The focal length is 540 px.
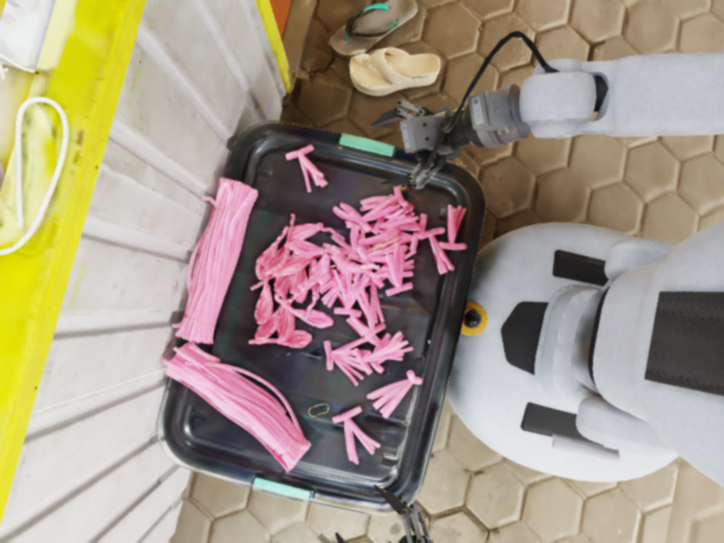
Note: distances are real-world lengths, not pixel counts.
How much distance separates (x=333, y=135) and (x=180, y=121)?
0.334 metres

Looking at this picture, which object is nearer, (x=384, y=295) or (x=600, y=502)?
(x=384, y=295)

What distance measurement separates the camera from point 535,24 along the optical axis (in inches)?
58.76

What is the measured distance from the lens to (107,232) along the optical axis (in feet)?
2.236

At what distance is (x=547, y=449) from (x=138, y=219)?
3.018 ft

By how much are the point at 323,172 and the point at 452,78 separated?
0.633 m

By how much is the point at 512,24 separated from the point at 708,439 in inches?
53.44

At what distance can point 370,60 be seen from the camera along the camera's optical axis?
140.1 centimetres

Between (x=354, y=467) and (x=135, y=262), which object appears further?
(x=354, y=467)

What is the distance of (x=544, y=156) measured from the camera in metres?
1.464

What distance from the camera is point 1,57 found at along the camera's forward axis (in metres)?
0.567

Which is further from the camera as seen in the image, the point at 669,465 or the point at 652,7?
the point at 652,7

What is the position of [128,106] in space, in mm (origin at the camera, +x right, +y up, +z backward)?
(-276, 194, -639)

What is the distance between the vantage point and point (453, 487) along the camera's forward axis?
4.573 ft

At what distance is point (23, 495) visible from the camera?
1.996ft

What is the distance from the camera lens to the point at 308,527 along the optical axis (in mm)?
1381

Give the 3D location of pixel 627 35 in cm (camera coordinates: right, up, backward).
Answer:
(73.3, 65.3, -149.5)
